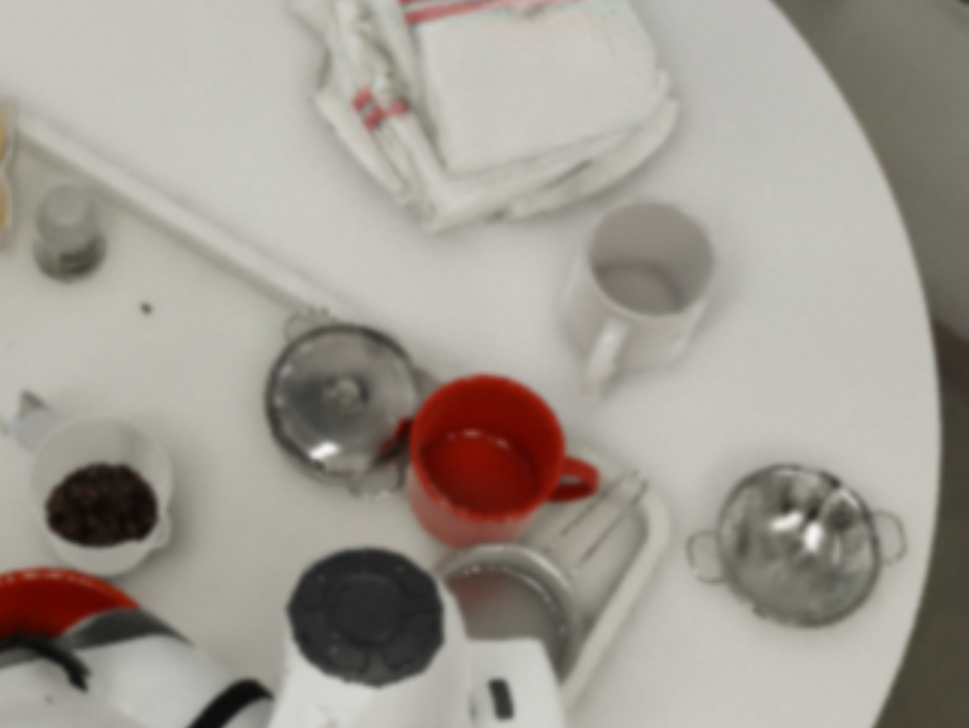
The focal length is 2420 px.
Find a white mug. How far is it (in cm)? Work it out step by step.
Pixel: (635, 249)
Endpoints: (581, 398), (679, 203)
Apparent size = sqrt((679 - 581)^2 + (398 - 203)^2) = 218 px
Actual size ≈ 13.2 cm
Depth = focal length * actual size / apparent size = 2420 * 13.2 / 218 = 146.5 cm
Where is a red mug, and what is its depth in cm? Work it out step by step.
Pixel: (508, 457)
Endpoints: (410, 502), (555, 418)
Apparent size = sqrt((555 - 410)^2 + (502 - 418)^2) = 168 px
Actual size ≈ 10.3 cm
Depth = focal length * actual size / apparent size = 2420 * 10.3 / 168 = 148.4 cm
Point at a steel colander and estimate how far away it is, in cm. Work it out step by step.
Pixel: (804, 493)
Endpoints: (723, 498), (868, 595)
Apparent size = sqrt((868 - 723)^2 + (595 - 498)^2) = 174 px
Actual size ≈ 10.0 cm
Depth = focal length * actual size / apparent size = 2420 * 10.0 / 174 = 139.1 cm
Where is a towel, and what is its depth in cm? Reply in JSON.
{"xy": [538, 49], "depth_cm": 152.7}
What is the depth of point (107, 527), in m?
1.441
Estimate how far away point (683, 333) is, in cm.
147.3
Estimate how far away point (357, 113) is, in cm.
155.3
